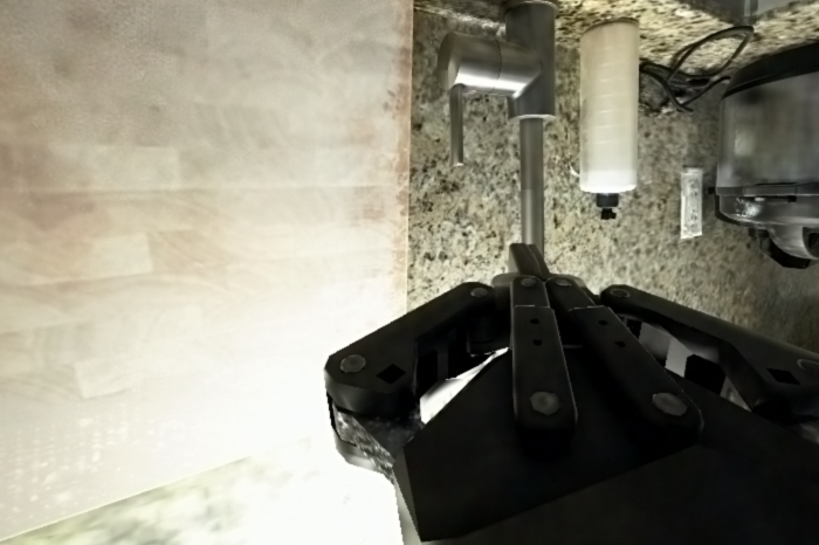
<question>The white soap bottle at x=611, y=63 — how far ahead of the fingertips along the approach axis?
a: 91cm
b: 60cm
c: 26cm
d: 39cm</question>
<answer>c</answer>
<question>gripper to the white soap bottle at x=611, y=63: go left or go right?
a: left
b: right</question>
<answer>b</answer>
<question>To have my jaws aim straight at the white soap bottle at x=611, y=63, which way in my camera view: up or down?
a: up
b: down</question>
<answer>a</answer>
<question>How far is the tap lever handle at x=465, y=68 from where the picture was taken?
a: 20cm
b: 9cm
c: 13cm
d: 30cm</question>
<answer>d</answer>
